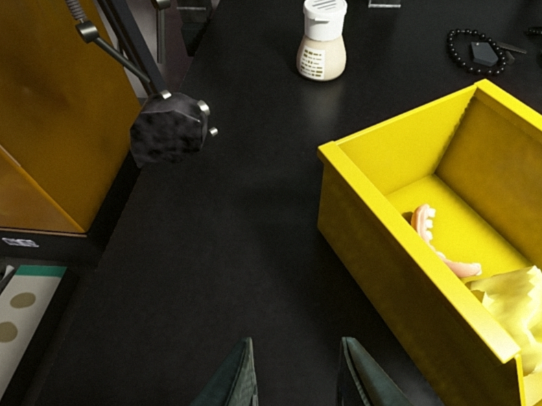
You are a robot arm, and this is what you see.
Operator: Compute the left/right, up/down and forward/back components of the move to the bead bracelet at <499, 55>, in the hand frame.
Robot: right: 8.7 inches / up: 3.6 inches / forward: 12.5 inches
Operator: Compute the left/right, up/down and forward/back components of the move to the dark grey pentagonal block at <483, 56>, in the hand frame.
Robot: right: 8.0 inches / up: 3.5 inches / forward: 12.4 inches
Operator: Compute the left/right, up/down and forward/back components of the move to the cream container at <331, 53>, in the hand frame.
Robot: right: 1.6 inches / up: 3.6 inches / forward: 11.1 inches
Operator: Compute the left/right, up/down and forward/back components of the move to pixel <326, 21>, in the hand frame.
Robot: right: 1.4 inches / up: 4.5 inches / forward: 10.5 inches
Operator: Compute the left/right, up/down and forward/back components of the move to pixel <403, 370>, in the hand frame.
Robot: right: 2.5 inches / down: 3.0 inches / forward: 2.5 inches
